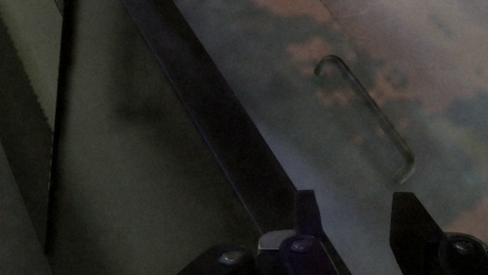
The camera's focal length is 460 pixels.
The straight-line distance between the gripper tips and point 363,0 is 13.9 inches.
